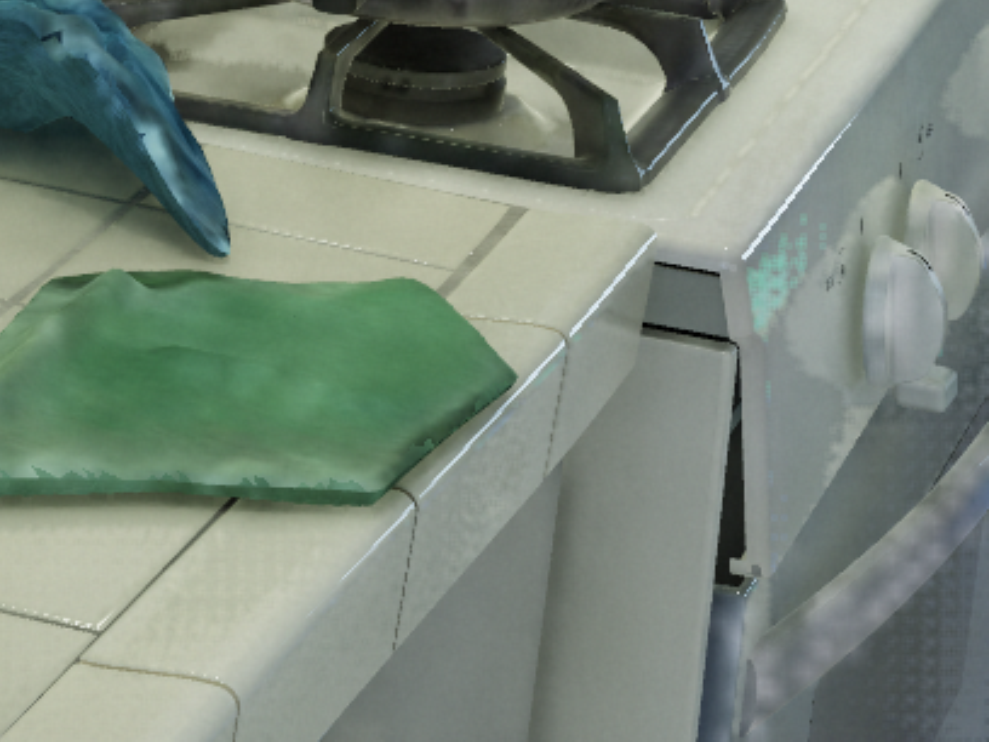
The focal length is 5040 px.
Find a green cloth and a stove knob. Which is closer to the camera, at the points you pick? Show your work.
Green cloth: pixel (306, 401), depth: about 146.0 cm
Stove knob: pixel (917, 306), depth: about 184.0 cm
Comparison: 146.0 < 184.0
Closer: green cloth
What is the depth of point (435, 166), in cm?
174.8
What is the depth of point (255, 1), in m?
1.832
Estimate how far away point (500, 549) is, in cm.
162.3
